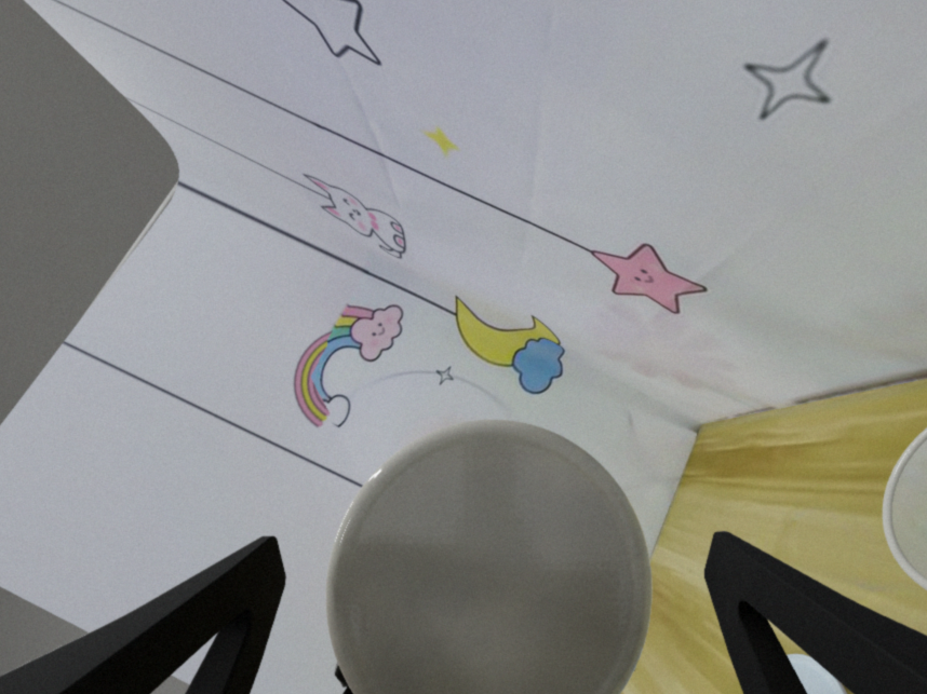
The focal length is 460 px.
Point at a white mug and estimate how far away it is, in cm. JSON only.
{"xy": [546, 628], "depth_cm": 11.5}
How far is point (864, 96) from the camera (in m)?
0.19
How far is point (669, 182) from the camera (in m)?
0.29
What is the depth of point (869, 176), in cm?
22.3
